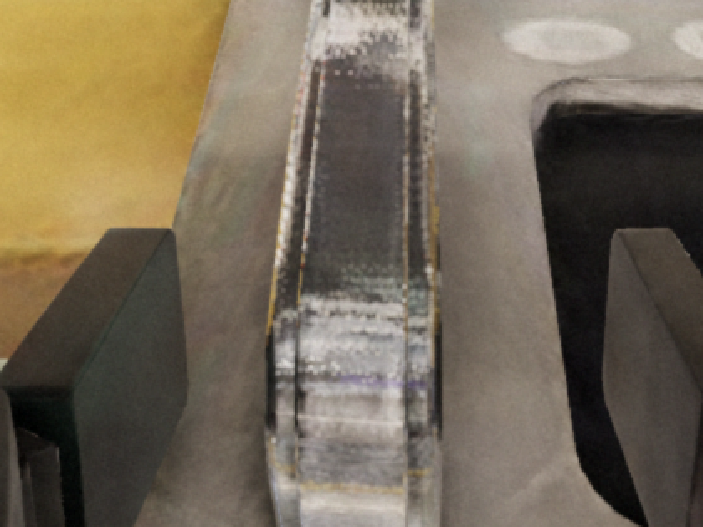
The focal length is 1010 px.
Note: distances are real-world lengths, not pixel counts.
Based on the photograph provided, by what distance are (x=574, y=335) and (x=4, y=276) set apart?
177mm

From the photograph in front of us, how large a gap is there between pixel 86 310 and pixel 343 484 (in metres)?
0.032

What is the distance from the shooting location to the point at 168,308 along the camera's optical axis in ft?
0.369

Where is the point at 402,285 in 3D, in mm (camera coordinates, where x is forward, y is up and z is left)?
(107, -2, -5)

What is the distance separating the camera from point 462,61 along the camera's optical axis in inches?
7.53

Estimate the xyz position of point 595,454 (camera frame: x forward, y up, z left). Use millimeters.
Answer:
(138, -26, -33)

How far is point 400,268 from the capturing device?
10.8 cm

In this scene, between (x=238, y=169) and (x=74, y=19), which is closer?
(x=238, y=169)

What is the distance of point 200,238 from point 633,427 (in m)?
0.079

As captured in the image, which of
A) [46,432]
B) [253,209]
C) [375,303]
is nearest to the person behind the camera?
[46,432]

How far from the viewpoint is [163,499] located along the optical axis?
126 millimetres

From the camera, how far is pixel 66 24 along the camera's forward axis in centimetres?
22.1

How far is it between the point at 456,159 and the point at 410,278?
0.064m

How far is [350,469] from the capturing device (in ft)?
0.343

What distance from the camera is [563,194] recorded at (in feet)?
0.578

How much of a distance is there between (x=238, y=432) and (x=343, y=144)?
4.0 cm

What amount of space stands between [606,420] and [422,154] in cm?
4.9

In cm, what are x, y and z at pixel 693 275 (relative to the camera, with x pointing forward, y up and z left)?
(9.7, -0.1, -3.3)

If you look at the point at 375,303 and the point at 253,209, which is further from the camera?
the point at 253,209

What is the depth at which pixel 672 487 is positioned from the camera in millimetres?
88

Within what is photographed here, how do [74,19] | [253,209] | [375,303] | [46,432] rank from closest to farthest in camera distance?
1. [46,432]
2. [375,303]
3. [253,209]
4. [74,19]

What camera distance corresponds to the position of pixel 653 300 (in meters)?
0.093
